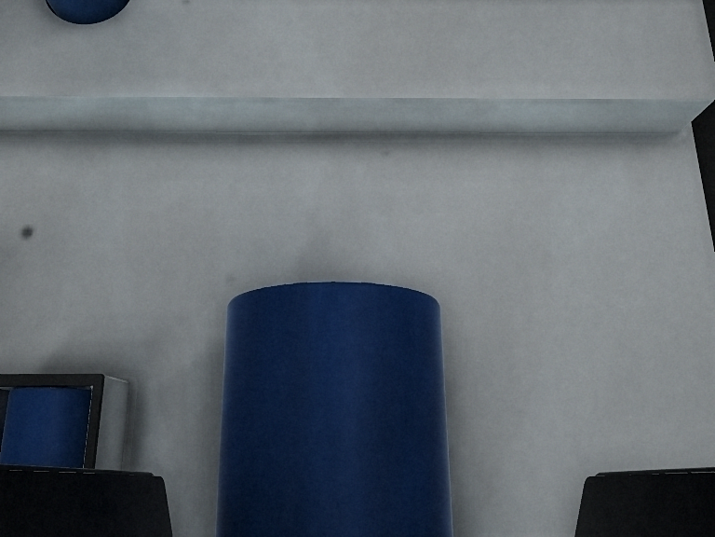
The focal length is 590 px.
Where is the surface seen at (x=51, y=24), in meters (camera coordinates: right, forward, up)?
(-0.057, 0.111, 0.046)

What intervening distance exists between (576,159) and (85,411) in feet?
0.335

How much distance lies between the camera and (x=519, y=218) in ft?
0.383

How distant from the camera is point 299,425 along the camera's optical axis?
74 millimetres

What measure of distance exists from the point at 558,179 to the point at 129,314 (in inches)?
3.43

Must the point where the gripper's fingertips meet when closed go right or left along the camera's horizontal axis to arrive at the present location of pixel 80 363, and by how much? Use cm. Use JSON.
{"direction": "left", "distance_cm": 5.2}

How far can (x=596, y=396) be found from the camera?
0.353 ft

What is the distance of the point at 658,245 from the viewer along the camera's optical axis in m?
0.116

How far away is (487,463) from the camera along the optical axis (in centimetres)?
10.4

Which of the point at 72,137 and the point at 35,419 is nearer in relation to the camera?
the point at 35,419

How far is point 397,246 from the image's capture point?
115 millimetres

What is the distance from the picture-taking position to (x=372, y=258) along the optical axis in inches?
4.49

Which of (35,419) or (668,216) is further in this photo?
(668,216)

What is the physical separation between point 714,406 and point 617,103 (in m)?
0.058

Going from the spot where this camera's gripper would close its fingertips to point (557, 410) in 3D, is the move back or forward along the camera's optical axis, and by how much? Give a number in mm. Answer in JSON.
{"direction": "forward", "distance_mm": 28}

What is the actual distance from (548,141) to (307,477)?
0.085 m

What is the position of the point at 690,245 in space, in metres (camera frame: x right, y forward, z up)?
(0.065, 0.116, 0.004)

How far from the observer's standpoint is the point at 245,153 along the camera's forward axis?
4.71 inches

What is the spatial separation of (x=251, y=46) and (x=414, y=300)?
0.198 feet

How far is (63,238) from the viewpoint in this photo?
11.4cm

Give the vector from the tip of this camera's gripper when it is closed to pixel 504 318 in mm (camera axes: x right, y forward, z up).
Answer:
(25, 33, 22)

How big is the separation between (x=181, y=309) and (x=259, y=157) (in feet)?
0.111

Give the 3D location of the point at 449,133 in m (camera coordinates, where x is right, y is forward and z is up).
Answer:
(0.019, 0.121, 0.027)

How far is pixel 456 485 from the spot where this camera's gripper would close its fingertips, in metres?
0.029
